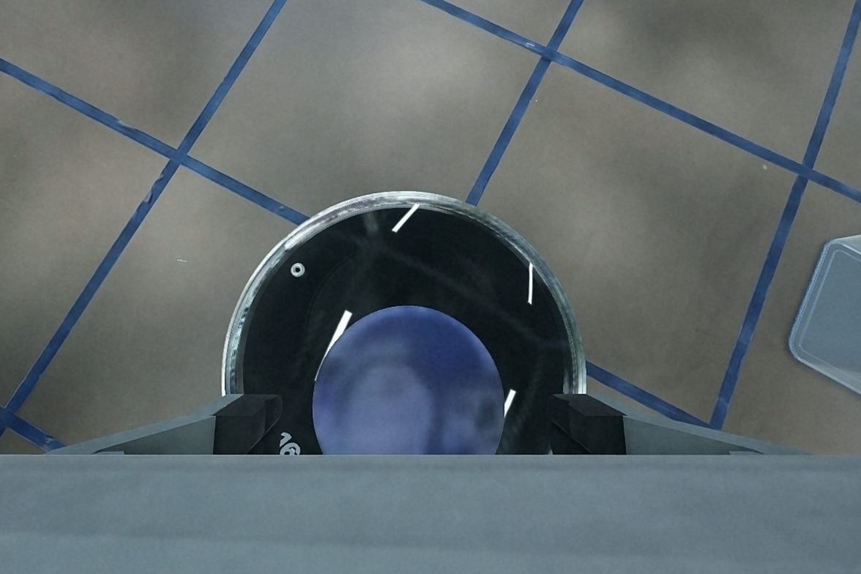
Prompt: Estimate depth: point 86,376. Answer in a sentence.
Response: Point 86,376 lies at roughly 8.5 in from the camera.

Prompt: Still short of point 76,340 after the jaws advance 10 in straight ahead? (Y/N)
Response: N

Prompt: Exercise: find the lateral displacement from the fingertips to point 86,376. Answer in a sentence.
Response: Laterally, point 86,376 lies away from the gripper tips by 9.7 in to the left.

